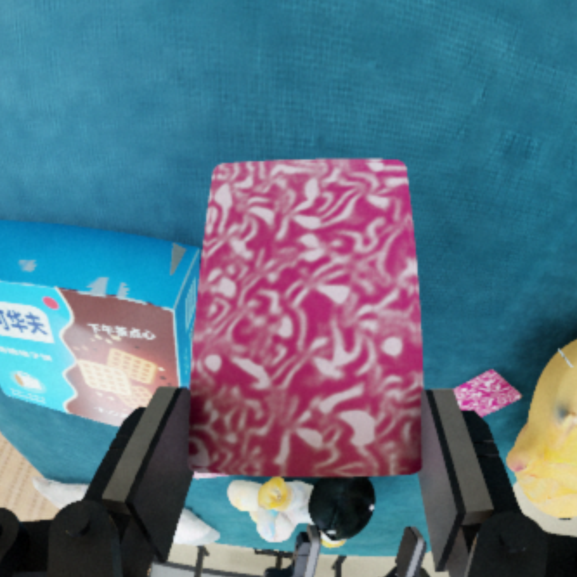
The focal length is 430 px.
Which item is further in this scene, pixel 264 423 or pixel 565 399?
pixel 565 399

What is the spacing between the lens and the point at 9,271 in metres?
0.21

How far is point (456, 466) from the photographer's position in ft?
0.22

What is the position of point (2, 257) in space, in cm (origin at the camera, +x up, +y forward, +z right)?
(2.2, 21.6, -17.2)

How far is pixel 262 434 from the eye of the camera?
0.10 m

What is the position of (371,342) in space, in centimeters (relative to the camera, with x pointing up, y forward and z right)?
(-1.3, 10.1, 2.0)

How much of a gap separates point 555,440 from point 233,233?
0.23 m

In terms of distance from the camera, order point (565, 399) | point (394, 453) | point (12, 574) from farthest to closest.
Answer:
1. point (565, 399)
2. point (394, 453)
3. point (12, 574)

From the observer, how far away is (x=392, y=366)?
0.10 m

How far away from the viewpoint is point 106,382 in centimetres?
25.7

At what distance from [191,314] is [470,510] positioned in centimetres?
21.4

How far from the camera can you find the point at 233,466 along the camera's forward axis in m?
0.09

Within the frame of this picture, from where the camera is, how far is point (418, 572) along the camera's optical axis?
10.19 inches

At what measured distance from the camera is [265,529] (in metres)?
0.40

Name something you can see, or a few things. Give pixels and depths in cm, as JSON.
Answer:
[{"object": "white toy", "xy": [272, 512], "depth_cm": 40.4}, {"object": "playing card", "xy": [321, 243], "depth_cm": 11.1}]

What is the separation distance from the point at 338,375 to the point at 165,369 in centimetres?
16.7

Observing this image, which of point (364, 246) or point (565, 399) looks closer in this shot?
point (364, 246)

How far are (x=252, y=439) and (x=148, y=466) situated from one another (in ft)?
0.09
